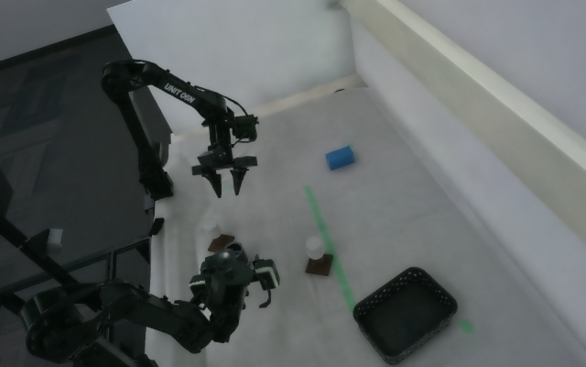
[request] If I drew a straight line from the black basket located at (417, 322) to the spot at (190, 153), how long would it be? A rough figure will do.
[reply] 1.0 metres
[request] If I drew a straight line from the spot at (374, 112) to the blue block located at (341, 160), how long would it be? A rough figure will do.
[reply] 0.3 metres
[request] If I drew a straight line from the spot at (339, 144) to the spot at (298, 269), how long would it be? A rough figure will do.
[reply] 0.5 metres
[request] If I drew a straight line from the spot at (355, 116) to the spot at (504, 357), how long would it be? A rough figure will do.
[reply] 0.9 metres
